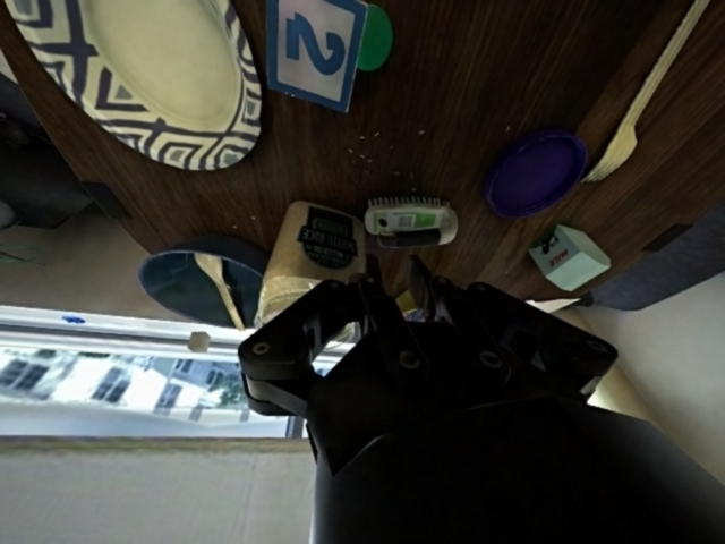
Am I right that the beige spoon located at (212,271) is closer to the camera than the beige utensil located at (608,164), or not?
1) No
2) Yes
1
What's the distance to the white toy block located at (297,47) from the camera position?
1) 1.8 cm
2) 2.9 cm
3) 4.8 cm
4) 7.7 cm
4
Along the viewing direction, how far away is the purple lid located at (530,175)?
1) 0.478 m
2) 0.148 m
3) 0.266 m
3
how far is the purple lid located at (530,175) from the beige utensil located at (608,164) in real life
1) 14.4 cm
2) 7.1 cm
2
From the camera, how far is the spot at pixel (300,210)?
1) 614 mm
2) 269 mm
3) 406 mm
2
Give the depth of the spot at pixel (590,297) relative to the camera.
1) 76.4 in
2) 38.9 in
2
